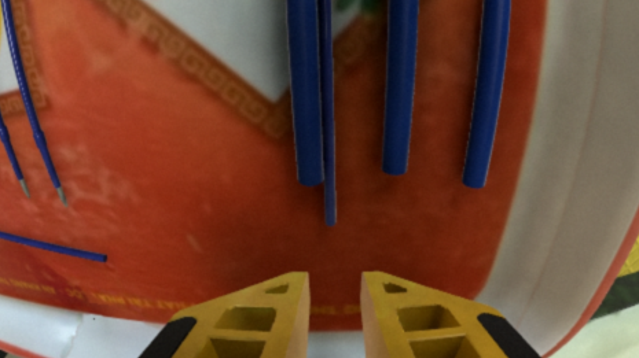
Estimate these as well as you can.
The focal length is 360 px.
Prompt: In the picture from the camera on the wrist, what's the up/down difference between the blue rod @ (x=476, y=169) and the gripper's direction line? A rough figure will do.
Response: 1 inch up

Prompt: Horizontal alignment with the blue rod @ (x=476, y=169) requires moving which way, left or right?
Response: right

Prompt: Could you tell me how far to the left or right the spot at pixel (x=79, y=206) is from the fingers? A rough figure will do.
Response: 4 inches to the left

Prompt: Say whether I should move up or down, in my camera's view, to point at the spot at pixel (x=79, y=206).
Response: up

Prompt: In the wrist view, how should the gripper be shifted to sit in line with the spot at pixel (x=234, y=205)? A rough figure will do.
Response: 1 inch to the left / 1 inch up

